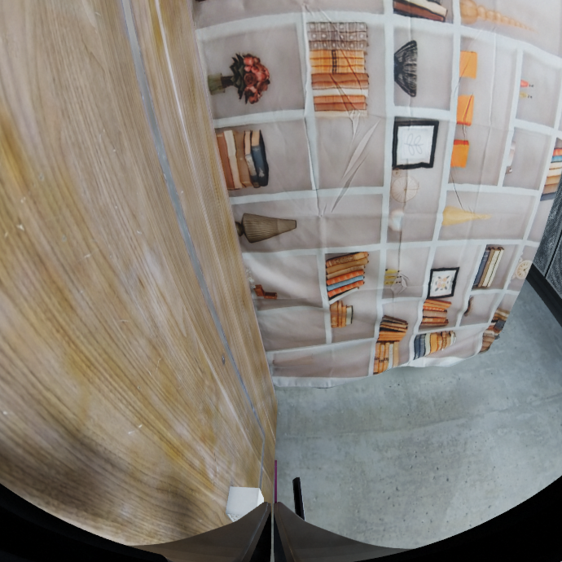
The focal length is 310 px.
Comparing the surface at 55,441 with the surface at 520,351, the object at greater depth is the surface at 520,351.
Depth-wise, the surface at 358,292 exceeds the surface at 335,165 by 0.236 m.
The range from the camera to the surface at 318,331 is 0.929 m.
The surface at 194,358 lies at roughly 0.388 m from the camera.
